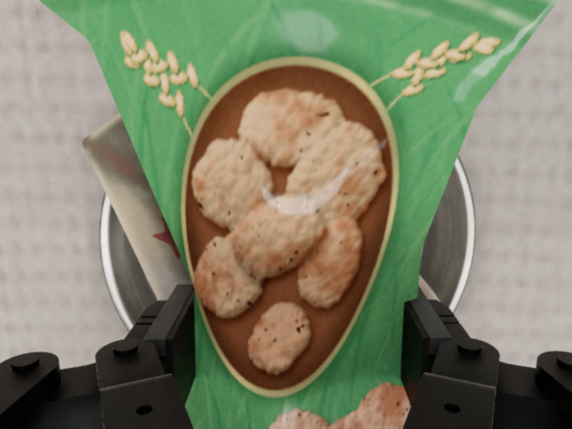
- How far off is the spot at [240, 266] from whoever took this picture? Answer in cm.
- The spot at [240, 266] lies at roughly 12.5 centimetres from the camera.
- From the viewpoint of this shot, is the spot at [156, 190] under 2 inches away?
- No
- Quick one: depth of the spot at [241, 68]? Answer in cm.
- From where the picture was taken, the spot at [241, 68] is about 11.2 centimetres away.
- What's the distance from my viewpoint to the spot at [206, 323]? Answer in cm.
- Measured from the camera, the spot at [206, 323] is 13.9 centimetres away.
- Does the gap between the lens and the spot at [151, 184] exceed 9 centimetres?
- Yes
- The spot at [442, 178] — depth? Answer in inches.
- The range from the camera to the spot at [442, 178] is 5.1 inches.
